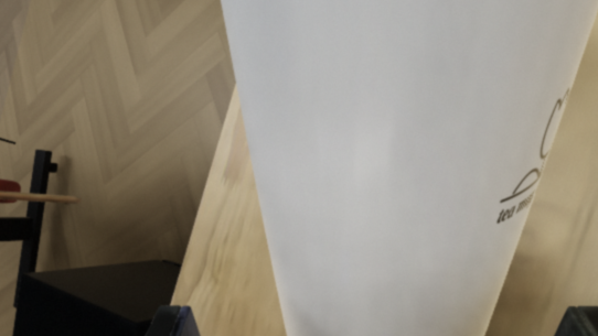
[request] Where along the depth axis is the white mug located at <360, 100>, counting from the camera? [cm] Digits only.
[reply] 7
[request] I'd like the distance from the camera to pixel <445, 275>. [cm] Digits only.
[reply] 9
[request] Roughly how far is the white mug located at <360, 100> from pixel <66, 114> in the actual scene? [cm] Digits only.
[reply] 185
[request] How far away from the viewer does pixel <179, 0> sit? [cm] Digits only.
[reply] 139
